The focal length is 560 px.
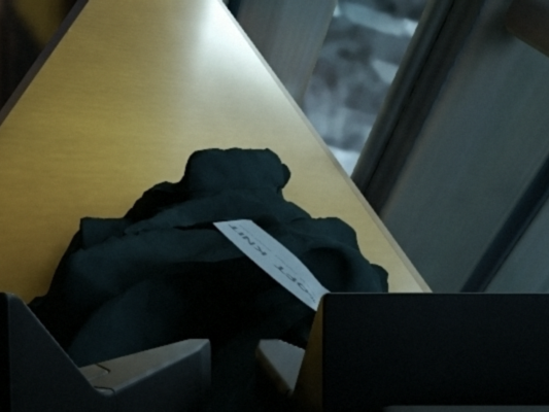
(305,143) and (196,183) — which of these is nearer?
(196,183)

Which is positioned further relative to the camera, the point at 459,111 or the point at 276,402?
the point at 459,111

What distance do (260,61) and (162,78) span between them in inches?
5.99

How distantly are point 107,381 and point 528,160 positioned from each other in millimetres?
533

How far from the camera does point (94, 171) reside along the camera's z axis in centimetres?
37.6

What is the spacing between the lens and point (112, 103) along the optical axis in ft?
1.504

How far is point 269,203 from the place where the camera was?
26.7 centimetres

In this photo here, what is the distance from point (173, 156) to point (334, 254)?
25.7cm

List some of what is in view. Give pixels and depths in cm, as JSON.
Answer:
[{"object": "laptop", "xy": [21, 26], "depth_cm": 39.1}]

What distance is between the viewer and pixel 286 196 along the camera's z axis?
42.2 cm

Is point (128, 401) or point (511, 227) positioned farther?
point (511, 227)

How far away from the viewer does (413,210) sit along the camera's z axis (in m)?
0.520

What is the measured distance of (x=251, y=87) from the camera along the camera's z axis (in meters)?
0.572

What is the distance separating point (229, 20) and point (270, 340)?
677 mm

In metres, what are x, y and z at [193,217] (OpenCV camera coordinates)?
(-0.036, 0.005, 0.247)

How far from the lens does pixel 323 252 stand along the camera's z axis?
7.42 inches

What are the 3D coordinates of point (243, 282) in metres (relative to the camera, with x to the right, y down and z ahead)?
(-0.008, 0.021, 0.154)

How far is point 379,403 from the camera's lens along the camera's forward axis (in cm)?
4.4
